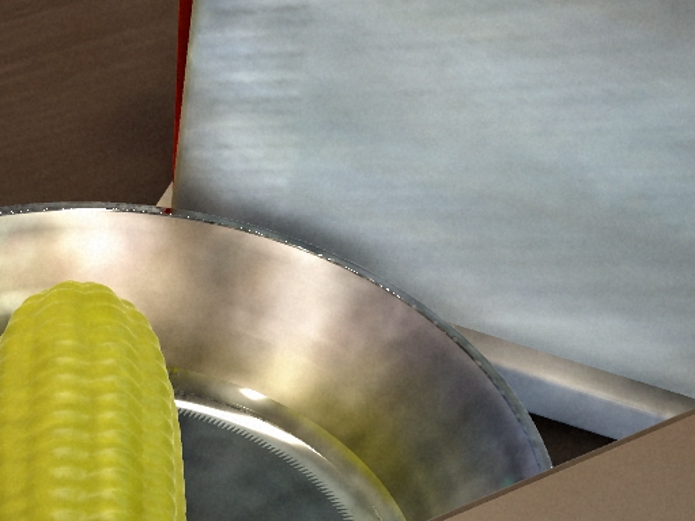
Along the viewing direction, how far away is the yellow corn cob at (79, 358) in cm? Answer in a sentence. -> Looking through the camera, the yellow corn cob at (79, 358) is about 44.0 cm away.
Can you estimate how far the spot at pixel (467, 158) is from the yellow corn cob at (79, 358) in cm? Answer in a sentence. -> The yellow corn cob at (79, 358) and the spot at pixel (467, 158) sit about 7.8 cm from each other.
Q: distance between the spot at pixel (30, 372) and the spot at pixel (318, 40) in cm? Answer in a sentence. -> The direct distance between the spot at pixel (30, 372) and the spot at pixel (318, 40) works out to 7.6 cm.
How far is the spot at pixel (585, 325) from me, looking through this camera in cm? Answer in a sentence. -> Along the camera's viewing axis, the spot at pixel (585, 325) is 48.7 cm out.
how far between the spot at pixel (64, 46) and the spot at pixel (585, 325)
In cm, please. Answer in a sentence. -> The distance of the spot at pixel (64, 46) from the spot at pixel (585, 325) is about 13.4 cm.
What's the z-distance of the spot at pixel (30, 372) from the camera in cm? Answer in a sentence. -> The depth at the spot at pixel (30, 372) is 44.1 cm.
